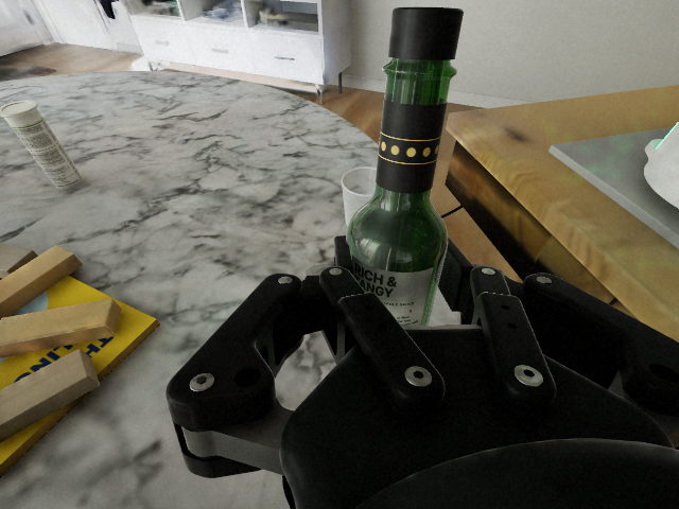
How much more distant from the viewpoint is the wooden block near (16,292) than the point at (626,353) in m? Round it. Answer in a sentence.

The additional distance from the camera to the wooden block near (16,292), beyond the point at (626,353), is 0.17 m.

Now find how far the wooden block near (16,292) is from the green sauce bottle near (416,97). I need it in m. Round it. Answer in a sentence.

The vector from the green sauce bottle near (416,97) to the wooden block near (16,292) has a length of 0.32 m.

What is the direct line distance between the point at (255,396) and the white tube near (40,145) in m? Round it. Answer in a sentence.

Taking depth into account, the point at (255,396) and the white tube near (40,145) are 0.43 m apart.

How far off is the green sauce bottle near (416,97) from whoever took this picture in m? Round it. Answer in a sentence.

The estimated depth of the green sauce bottle near (416,97) from the camera is 0.11 m.

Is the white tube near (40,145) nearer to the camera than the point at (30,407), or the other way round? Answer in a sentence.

Of the point at (30,407) and the white tube near (40,145), the camera is closer to the point at (30,407).

